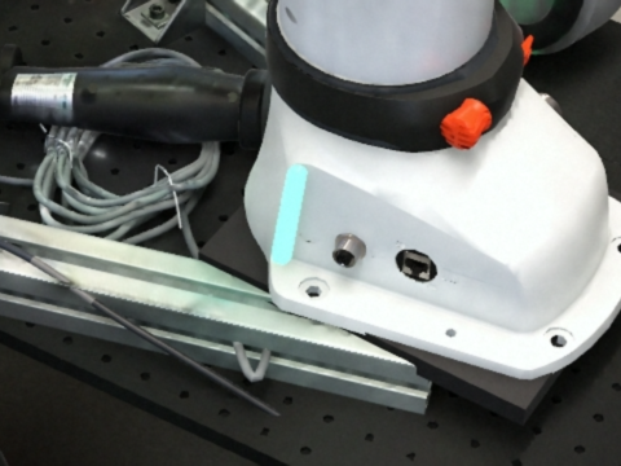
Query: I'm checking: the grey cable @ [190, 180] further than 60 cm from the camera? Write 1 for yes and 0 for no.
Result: 1
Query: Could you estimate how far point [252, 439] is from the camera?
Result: 112.9 cm
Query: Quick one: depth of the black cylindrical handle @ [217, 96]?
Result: 125.0 cm
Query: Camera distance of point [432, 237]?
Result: 109.1 cm
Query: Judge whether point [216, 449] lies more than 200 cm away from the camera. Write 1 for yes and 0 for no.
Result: 0
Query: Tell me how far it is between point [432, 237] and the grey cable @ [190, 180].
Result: 19.3 cm
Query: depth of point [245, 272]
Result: 115.2 cm
